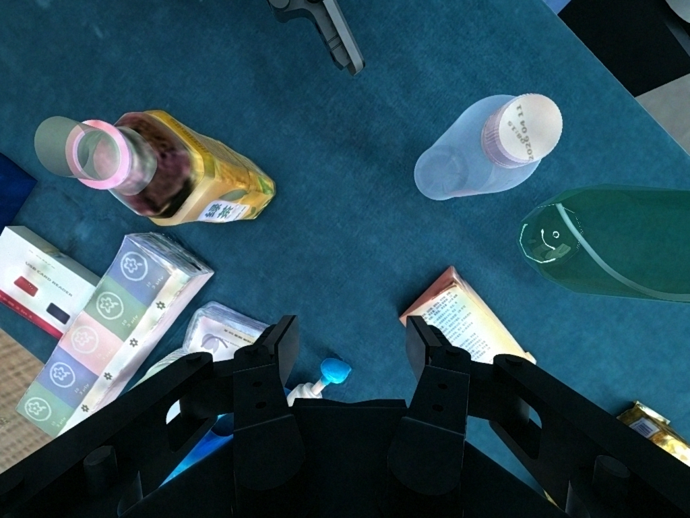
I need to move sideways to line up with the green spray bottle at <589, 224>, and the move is 18 centimetres to the right.
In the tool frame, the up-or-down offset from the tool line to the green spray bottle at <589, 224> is 6 centimetres up.
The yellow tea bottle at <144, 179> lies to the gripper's left.
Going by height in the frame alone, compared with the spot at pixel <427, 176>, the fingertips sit lower.
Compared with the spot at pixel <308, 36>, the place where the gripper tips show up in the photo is lower.
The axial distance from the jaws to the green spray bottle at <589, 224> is 8 centimetres.
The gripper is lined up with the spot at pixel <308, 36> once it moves 5 centimetres to the left and 25 centimetres up.
